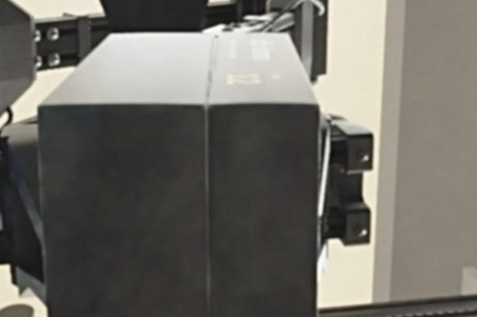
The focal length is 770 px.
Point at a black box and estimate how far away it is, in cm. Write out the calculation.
Pixel: (192, 241)
Edge pixels: (44, 282), (318, 282)
Size in the image = 318 − 44 = 274 px
True size ≈ 5.0 cm
Distance from the camera = focal length × true size ÷ size in the image = 770 × 5.0 ÷ 274 = 14.1 cm
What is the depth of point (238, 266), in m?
0.141
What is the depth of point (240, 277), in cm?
14.1
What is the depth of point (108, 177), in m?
0.138
